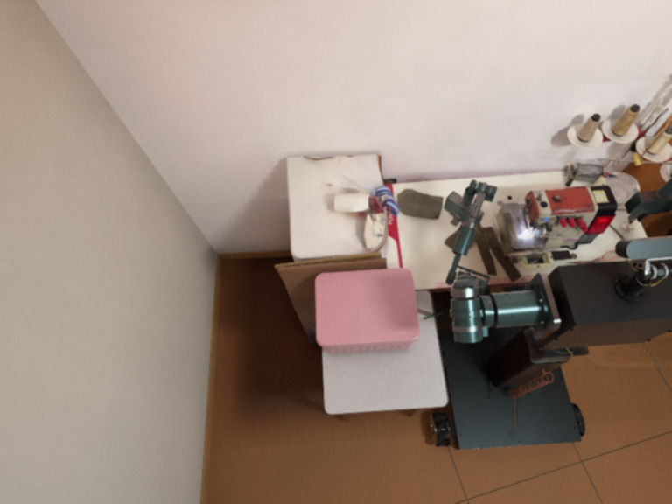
> So how far is the thread stand at (633, 136) from the beige thread cone at (594, 122)?
[1] 0.41 m
[2] 1.62 m
[3] 0.82 m
[4] 0.21 m
4
> Report the depth value at the pink lidded basket at (356, 303).
[1] 3.33 m
[2] 1.54 m
[3] 0.71 m
2
> Camera distance of the beige thread cone at (594, 122)?
[1] 1.59 m
[2] 1.05 m
1
